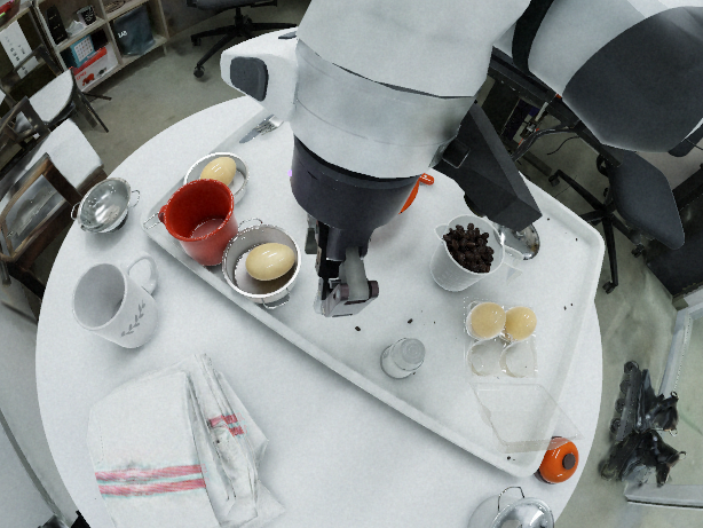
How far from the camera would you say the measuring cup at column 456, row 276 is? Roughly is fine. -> Estimated at 41 centimeters.
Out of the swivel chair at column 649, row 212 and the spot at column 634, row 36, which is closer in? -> The spot at column 634, row 36 sits closer.
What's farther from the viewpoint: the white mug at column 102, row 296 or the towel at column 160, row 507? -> The white mug is deeper.
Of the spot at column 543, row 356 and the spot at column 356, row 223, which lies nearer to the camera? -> Closer: the spot at column 356, row 223
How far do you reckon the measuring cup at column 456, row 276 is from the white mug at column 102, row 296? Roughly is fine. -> Best guess: 45 centimeters.
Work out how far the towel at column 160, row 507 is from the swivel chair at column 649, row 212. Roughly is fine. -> Somewhere around 164 centimeters.
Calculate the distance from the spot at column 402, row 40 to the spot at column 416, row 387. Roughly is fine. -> Straight line: 38 centimeters.
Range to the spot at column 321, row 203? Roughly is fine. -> Close to 19 centimeters.
